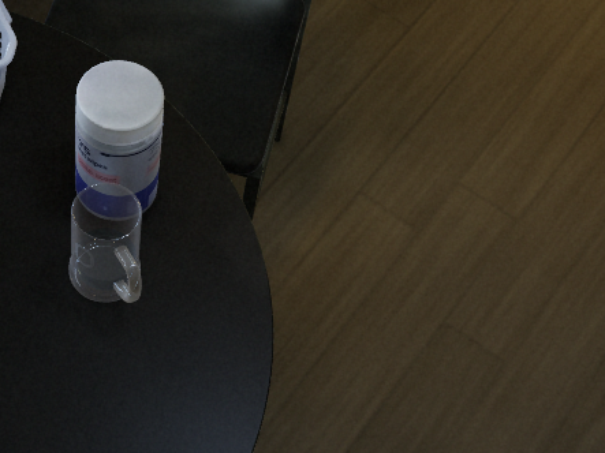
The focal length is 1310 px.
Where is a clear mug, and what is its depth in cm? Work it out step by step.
Location: (112, 231)
Opposite edges: (71, 242), (138, 242)
Apparent size = 138 − 71 = 67 px
Actual size ≈ 8.4 cm
Depth = focal length × actual size / apparent size = 1310 × 8.4 / 67 = 164.2 cm
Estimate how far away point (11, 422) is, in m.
1.608
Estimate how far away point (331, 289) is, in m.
2.632
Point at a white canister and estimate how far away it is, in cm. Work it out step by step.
Location: (120, 131)
Opposite edges: (75, 132), (161, 138)
Apparent size = √((161 − 75)² + (138 − 132)²) = 86 px
Actual size ≈ 10.6 cm
Depth = focal length × actual size / apparent size = 1310 × 10.6 / 86 = 161.5 cm
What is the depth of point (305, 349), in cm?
256.2
